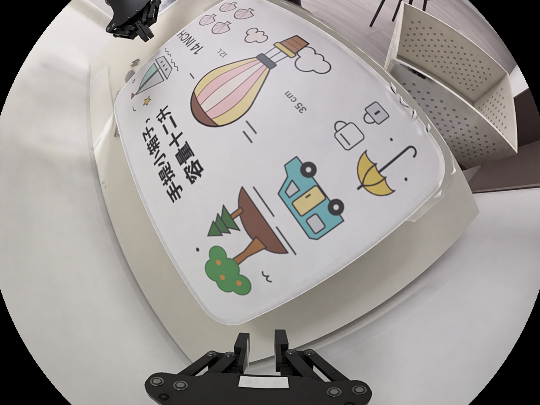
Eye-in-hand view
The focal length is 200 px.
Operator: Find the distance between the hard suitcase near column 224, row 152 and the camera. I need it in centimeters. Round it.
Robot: About 15 cm
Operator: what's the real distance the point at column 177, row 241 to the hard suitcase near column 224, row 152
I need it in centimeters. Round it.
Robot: About 9 cm
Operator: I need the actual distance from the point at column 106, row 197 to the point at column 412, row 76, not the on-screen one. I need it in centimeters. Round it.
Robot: About 72 cm
